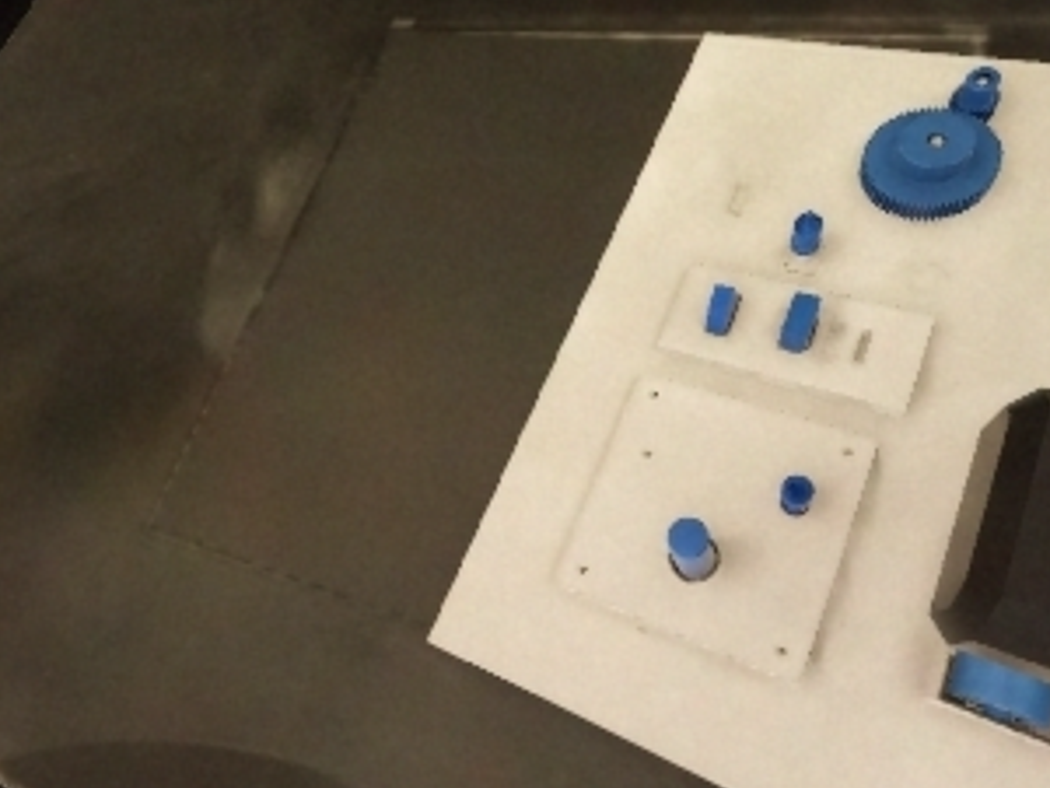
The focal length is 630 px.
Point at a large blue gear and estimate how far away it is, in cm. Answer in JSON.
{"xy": [974, 166], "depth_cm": 30.3}
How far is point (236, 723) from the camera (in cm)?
31.6
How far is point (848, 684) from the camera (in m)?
0.254
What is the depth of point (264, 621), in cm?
33.1
